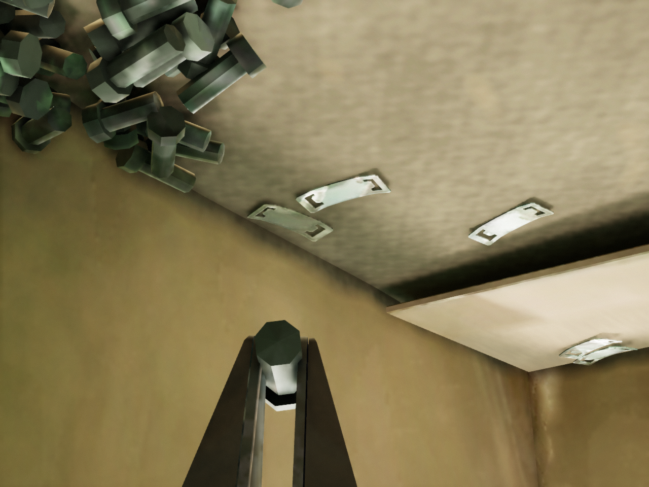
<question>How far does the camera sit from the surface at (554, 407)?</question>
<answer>Close to 37.7 cm.</answer>
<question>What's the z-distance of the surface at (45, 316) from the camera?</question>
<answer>Maybe 17.6 cm.</answer>
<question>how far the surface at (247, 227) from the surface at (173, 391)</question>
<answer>The distance is about 6.7 cm.</answer>
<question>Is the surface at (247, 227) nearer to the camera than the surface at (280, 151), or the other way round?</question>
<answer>I'd say the surface at (280, 151).</answer>
